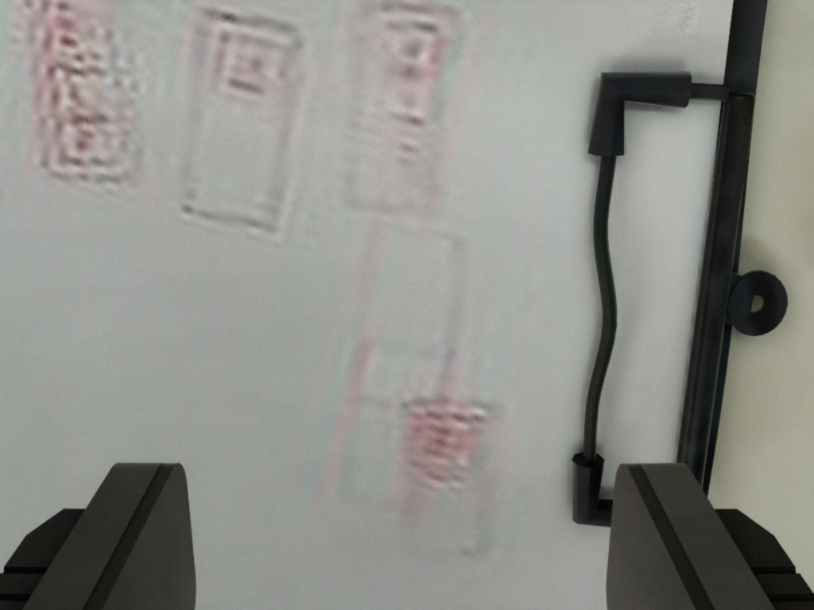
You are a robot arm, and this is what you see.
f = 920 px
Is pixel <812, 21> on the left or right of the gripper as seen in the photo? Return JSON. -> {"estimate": "right"}
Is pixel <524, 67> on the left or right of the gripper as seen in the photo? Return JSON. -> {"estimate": "right"}
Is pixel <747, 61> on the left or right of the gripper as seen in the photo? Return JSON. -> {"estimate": "right"}
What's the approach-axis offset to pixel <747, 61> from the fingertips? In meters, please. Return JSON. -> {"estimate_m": 0.090}
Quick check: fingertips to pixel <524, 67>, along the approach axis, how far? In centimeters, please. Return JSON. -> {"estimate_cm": 9.0}
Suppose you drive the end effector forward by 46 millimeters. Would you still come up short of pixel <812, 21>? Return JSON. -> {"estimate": true}
